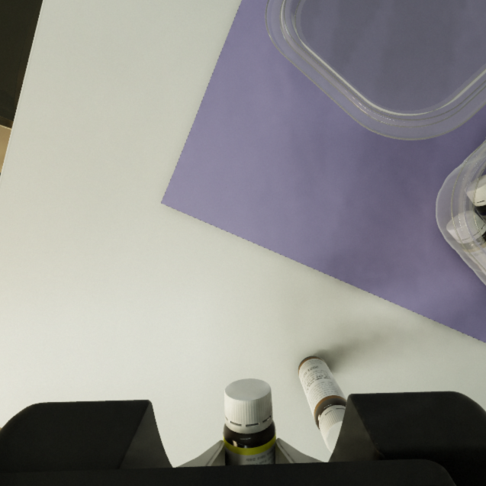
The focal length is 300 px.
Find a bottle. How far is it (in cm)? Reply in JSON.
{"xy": [317, 384], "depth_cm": 20.2}
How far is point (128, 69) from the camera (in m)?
0.222
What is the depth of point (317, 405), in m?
0.185
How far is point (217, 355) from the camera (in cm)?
23.9
